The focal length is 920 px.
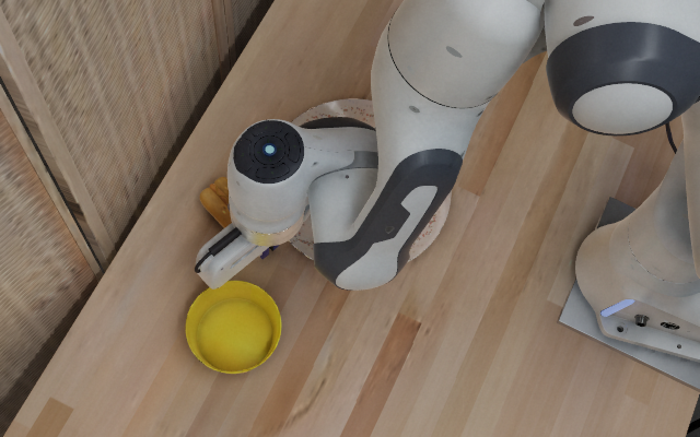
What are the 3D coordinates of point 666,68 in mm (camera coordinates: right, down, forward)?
(210, -100, 609)

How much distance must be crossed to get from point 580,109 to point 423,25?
5.53 inches

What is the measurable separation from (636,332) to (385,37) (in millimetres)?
617

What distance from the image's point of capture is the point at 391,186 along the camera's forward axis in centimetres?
81.8

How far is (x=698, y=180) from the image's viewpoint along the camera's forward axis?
840mm

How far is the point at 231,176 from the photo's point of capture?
3.079ft

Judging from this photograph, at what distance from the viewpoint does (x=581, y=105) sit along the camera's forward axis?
640 mm

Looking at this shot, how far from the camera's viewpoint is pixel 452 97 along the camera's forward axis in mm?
739

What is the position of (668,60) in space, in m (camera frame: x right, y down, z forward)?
(0.212, -0.105, 0.609)

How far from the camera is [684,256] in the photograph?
1.005 meters

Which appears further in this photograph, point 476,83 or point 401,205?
point 401,205

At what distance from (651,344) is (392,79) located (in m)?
0.614

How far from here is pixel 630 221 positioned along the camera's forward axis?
109.2cm

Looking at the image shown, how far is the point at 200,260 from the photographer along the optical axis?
1.040m

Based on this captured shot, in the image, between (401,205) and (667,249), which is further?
(667,249)

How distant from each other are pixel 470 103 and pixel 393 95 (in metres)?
0.066

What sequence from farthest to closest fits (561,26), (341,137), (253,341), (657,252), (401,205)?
1. (253,341)
2. (657,252)
3. (341,137)
4. (401,205)
5. (561,26)
